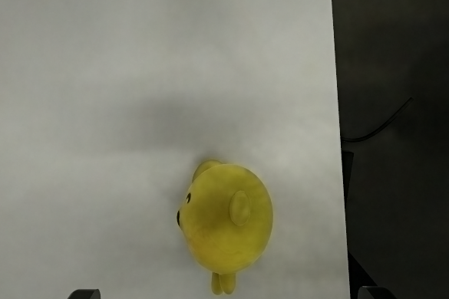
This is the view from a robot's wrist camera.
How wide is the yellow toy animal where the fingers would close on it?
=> 3.8cm
